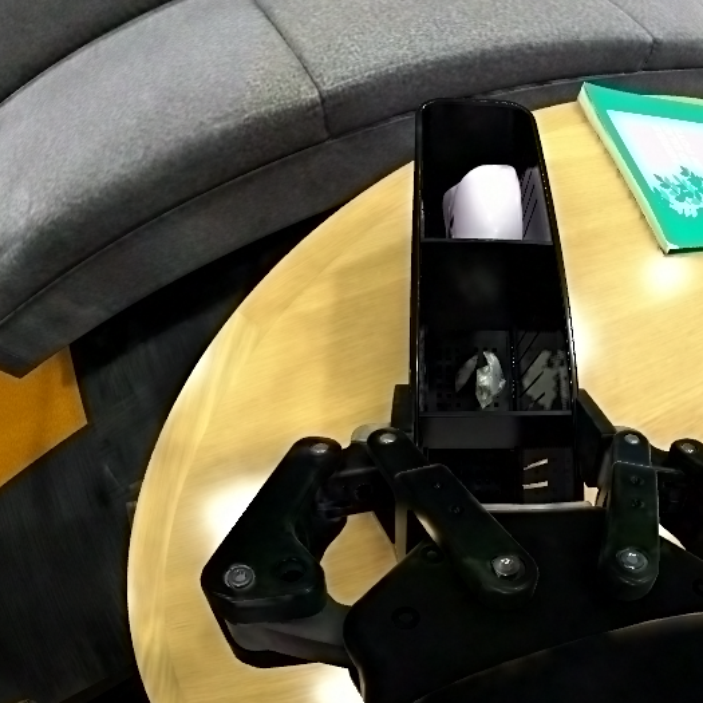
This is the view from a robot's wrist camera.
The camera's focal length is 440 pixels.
the surface at (553, 257) vs the surface at (430, 548) depth delta	8.3 cm
the crumpled silvery wrapper at (488, 388) range from camera	24.1 cm
measured distance the crumpled silvery wrapper at (488, 388) to the surface at (553, 257)	9.7 cm
